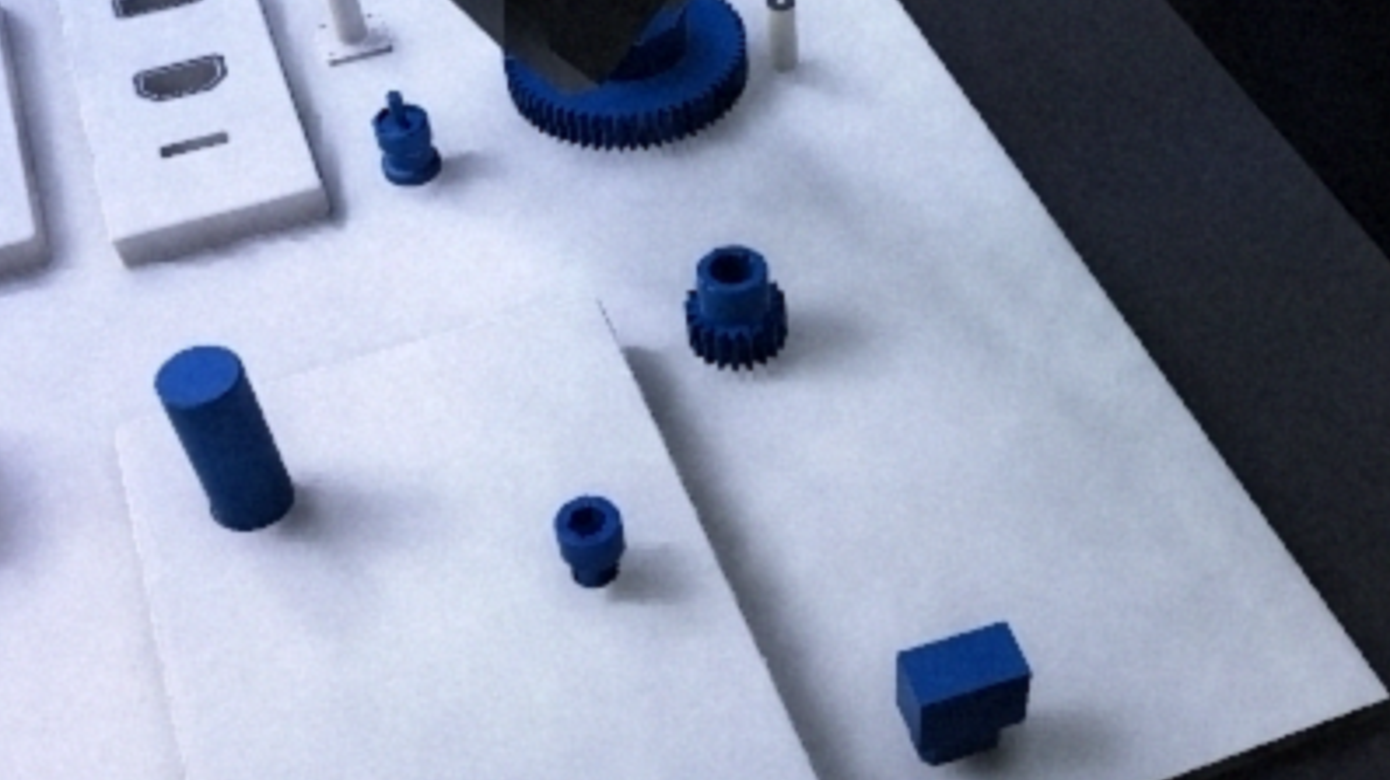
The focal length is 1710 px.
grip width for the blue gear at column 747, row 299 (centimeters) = 2.3
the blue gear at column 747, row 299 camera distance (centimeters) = 37.0
